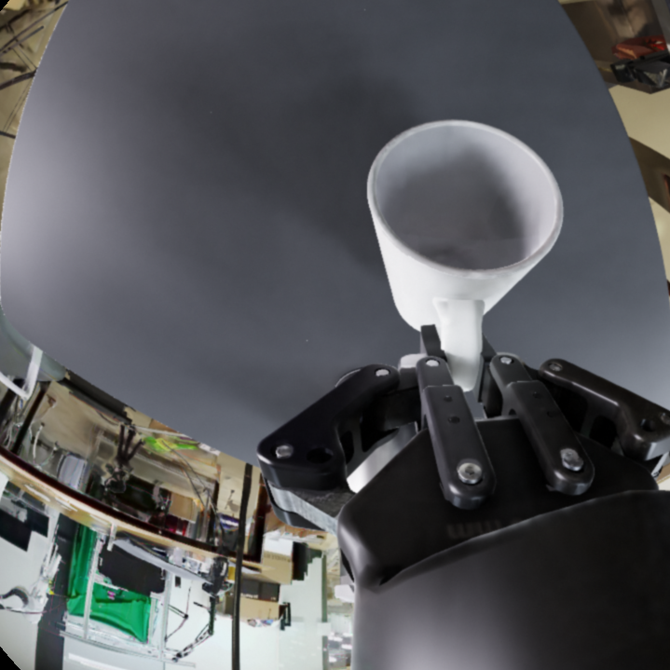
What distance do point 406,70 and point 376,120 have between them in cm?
4.1

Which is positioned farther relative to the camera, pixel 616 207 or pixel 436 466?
pixel 616 207

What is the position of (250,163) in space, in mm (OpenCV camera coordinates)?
(-65, -123, 227)

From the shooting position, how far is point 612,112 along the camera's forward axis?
15.8 centimetres

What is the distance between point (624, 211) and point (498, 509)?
303mm

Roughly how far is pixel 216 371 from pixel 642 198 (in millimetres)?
484

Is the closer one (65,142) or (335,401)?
(335,401)

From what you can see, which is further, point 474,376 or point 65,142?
point 65,142

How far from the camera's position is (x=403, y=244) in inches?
4.80

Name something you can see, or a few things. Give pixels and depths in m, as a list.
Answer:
- white mug (449,218): 0.206 m

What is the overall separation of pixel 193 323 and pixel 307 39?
0.281m

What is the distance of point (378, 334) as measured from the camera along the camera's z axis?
0.340 meters

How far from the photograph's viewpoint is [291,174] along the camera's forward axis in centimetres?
23.2

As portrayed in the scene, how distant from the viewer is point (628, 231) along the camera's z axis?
0.226m

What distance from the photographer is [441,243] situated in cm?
23.6

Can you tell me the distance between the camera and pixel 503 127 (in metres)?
0.189

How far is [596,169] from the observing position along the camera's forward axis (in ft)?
0.638

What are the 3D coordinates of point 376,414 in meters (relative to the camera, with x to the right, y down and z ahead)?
(0.014, 0.028, 0.120)
